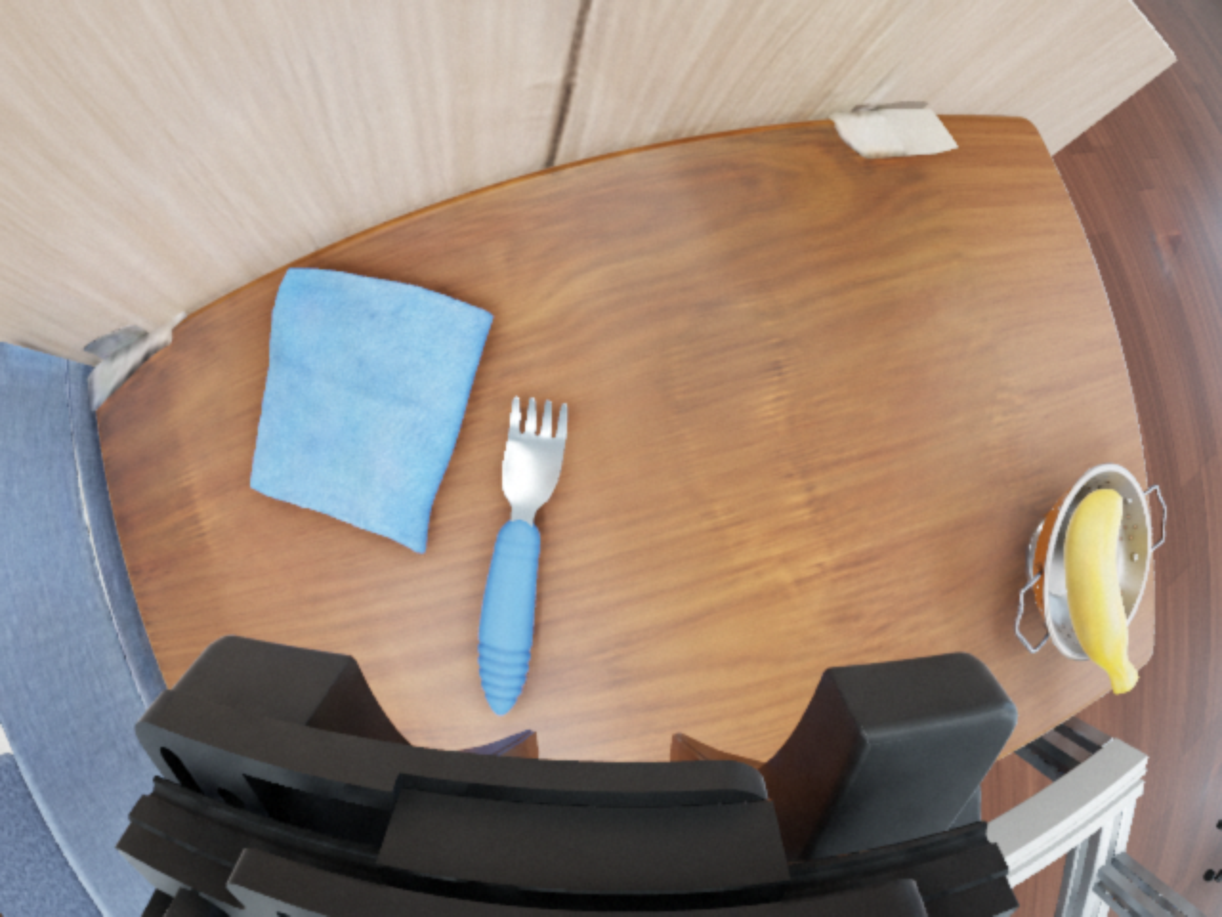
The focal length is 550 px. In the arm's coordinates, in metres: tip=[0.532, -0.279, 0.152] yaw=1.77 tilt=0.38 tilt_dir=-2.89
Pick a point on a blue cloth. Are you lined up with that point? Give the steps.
Blue cloth: pixel (365, 413)
Spot straight below the gripper: (612, 651)
Error right in the picture ≈ -0.113 m
Error up in the picture ≈ 0.104 m
Picture right, in the arm's axes = (cos(yaw), sin(yaw)) = (cos(1.77), sin(1.77)) = (-0.198, 0.980)
Picture up, in the arm's axes = (-sin(yaw), cos(yaw)) = (-0.980, -0.198)
Move = error right × picture right + error up × picture up = -0.113 × (-0.198, 0.980) + 0.104 × (-0.980, -0.198) = (-0.080, -0.131) m
New position = tip + move = (0.532, -0.279) + (-0.080, -0.131) = (0.452, -0.410) m
Distance to move = √((-0.080)² + (-0.131)²) = 0.153 m
Lined up (within 0.02 m)? 0.153 ≥ 0.02, so no
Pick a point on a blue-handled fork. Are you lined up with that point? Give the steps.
Blue-handled fork: pixel (508, 633)
Spot straight below the gripper: (612, 651)
Error right in the picture ≈ -0.044 m
Error up in the picture ≈ 0.012 m
Picture right, in the arm's axes = (cos(yaw), sin(yaw)) = (cos(1.77), sin(1.77)) = (-0.198, 0.980)
Picture up, in the arm's axes = (-sin(yaw), cos(yaw)) = (-0.980, -0.198)
Move = error right × picture right + error up × picture up = -0.044 × (-0.198, 0.980) + 0.012 × (-0.980, -0.198) = (-0.003, -0.045) m
New position = tip + move = (0.532, -0.279) + (-0.003, -0.045) = (0.529, -0.324) m
Distance to move = √((-0.003)² + (-0.045)²) = 0.045 m
Lined up (within 0.02 m)? 0.045 ≥ 0.02, so no
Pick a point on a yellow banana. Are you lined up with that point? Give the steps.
Yellow banana: pixel (1098, 574)
Spot straight below the gripper: (612, 651)
Error right in the picture ≈ 0.225 m
Error up in the picture ≈ 0.035 m
Picture right, in the arm's axes = (cos(yaw), sin(yaw)) = (cos(1.77), sin(1.77)) = (-0.198, 0.980)
Picture up, in the arm's axes = (-sin(yaw), cos(yaw)) = (-0.980, -0.198)
Move = error right × picture right + error up × picture up = 0.225 × (-0.198, 0.980) + 0.035 × (-0.980, -0.198) = (-0.079, 0.214) m
New position = tip + move = (0.532, -0.279) + (-0.079, 0.214) = (0.453, -0.065) m
Distance to move = √((-0.079)² + 0.214²) = 0.228 m
Lined up (within 0.02 m)? 0.228 ≥ 0.02, so no
